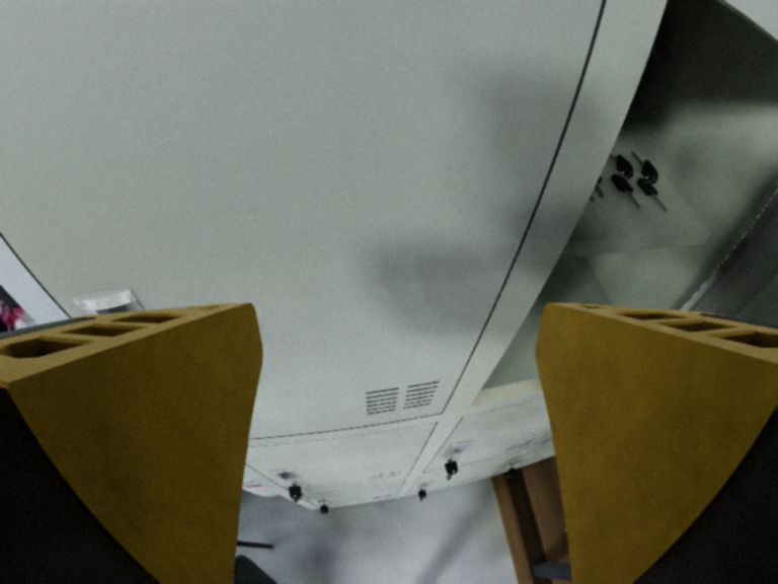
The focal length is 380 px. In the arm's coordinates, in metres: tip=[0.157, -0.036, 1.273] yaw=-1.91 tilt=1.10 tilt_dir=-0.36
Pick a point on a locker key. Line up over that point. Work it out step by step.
Locker key: pixel (623, 186)
Where the gripper would land: (374, 523)
Error right in the picture ≈ 0.244 m
Error up in the picture ≈ 0.241 m
Picture right, in the arm's axes = (cos(yaw), sin(yaw)) = (cos(-1.91), sin(-1.91)) = (-0.333, -0.943)
Picture up, in the arm's axes = (-sin(yaw), cos(yaw)) = (0.943, -0.333)
Move = error right · picture right + error up · picture up = 0.244 · (-0.333, -0.943) + 0.241 · (0.943, -0.333) = (0.146, -0.310) m
New position = tip + move = (0.157, -0.036) + (0.146, -0.310) = (0.303, -0.346) m
Length of the move = √(0.146² + (-0.310)²) = 0.343 m
Lined up to begin with (within 0.02 m)? 0.343 ≥ 0.02, so no
